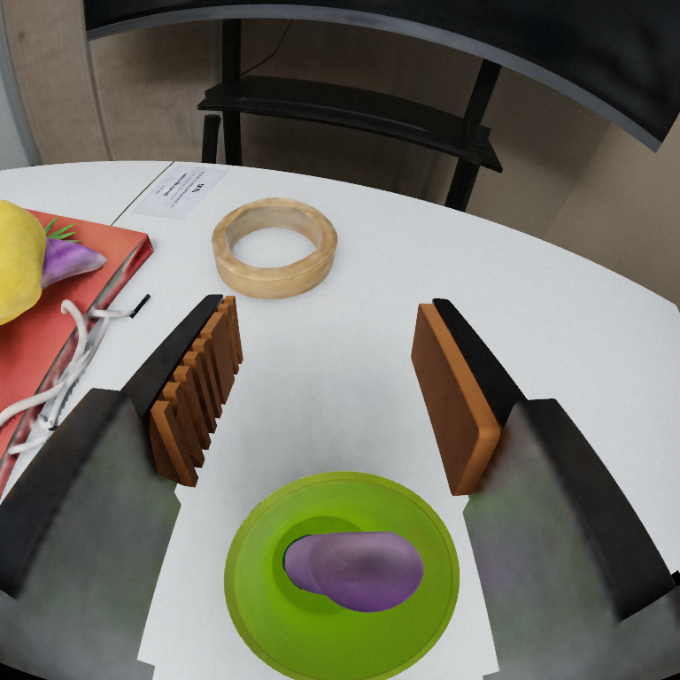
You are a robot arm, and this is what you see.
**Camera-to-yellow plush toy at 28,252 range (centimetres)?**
Somewhere near 16.1 cm.

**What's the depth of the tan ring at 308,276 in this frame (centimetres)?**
I'd estimate 24.4 cm.

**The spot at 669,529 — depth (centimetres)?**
Estimated at 17.2 cm.

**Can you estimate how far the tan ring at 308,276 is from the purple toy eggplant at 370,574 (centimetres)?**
Around 20.2 cm, point to point.

